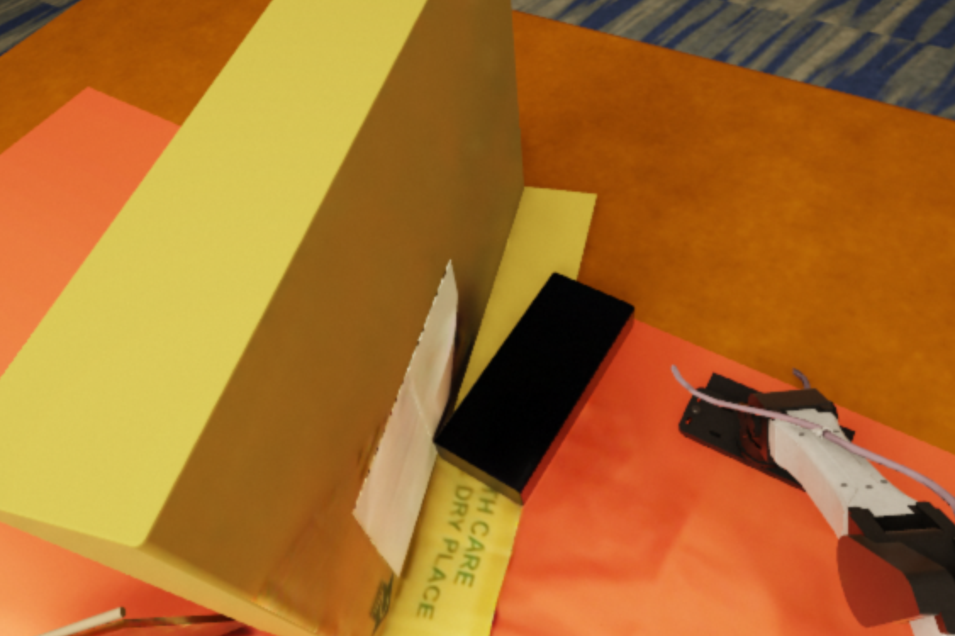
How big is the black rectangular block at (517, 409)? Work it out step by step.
Physical size ≈ 30.3 cm
Edge pixels: (476, 478), (592, 288)
Apparent size = sqrt((592 - 476)^2 + (478 - 288)^2) = 223 px
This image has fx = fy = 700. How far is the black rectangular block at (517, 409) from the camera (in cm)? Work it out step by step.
Depth = focal length * physical size / apparent size = 700 * 30.3 / 223 = 95.1 cm
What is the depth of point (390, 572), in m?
0.79
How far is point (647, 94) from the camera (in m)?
1.28
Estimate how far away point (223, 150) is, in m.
0.52
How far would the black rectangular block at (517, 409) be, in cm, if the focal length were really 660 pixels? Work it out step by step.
Depth = focal length * physical size / apparent size = 660 * 30.3 / 223 = 89.7 cm
